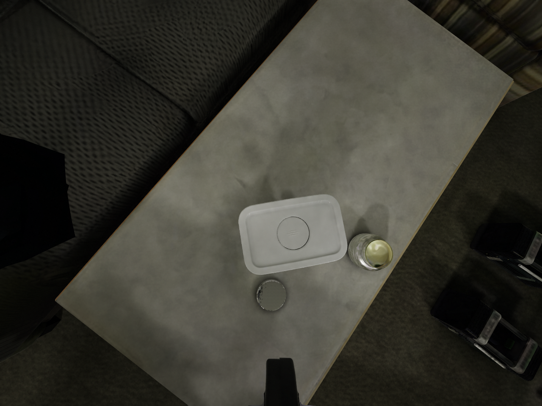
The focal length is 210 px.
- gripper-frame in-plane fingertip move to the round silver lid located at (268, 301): 1.0 centimeters to the left, then 7.3 centimeters down.
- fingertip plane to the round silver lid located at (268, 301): 35.3 centimeters.
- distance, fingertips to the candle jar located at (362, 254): 37.8 centimeters.
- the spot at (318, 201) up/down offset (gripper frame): 12.4 centimeters up.
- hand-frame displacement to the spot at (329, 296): 12.7 centimeters to the right, then 7.0 centimeters down, then 37.5 centimeters forward.
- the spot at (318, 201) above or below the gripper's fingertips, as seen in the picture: Above.
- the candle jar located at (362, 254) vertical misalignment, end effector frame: 2.8 centimeters up.
